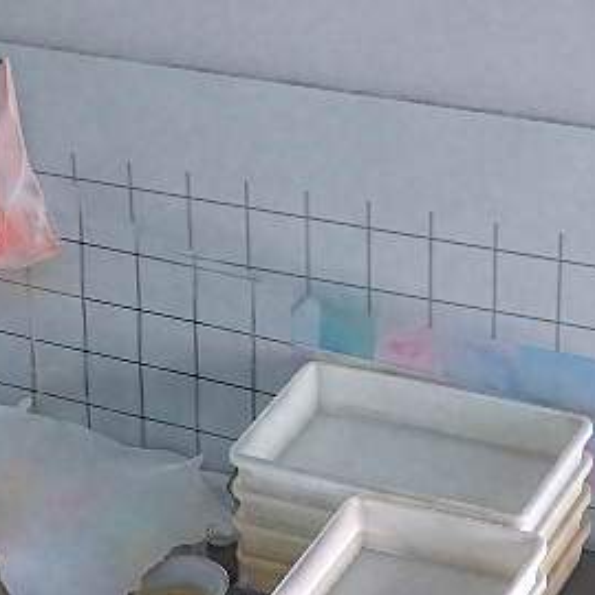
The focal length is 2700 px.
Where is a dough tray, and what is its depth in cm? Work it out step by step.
Location: (536, 448)
Edges: (255, 419), (563, 482)
Apparent size = sqrt((563 - 255)^2 + (482 - 419)^2) = 314 px
Physical size ≈ 47.3 cm
Depth = focal length * physical size / apparent size = 2700 * 47.3 / 314 = 406.7 cm
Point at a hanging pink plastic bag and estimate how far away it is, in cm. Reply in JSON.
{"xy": [5, 186], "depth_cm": 420.6}
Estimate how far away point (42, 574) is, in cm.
395.7
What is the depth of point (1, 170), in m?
4.210
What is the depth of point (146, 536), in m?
4.070
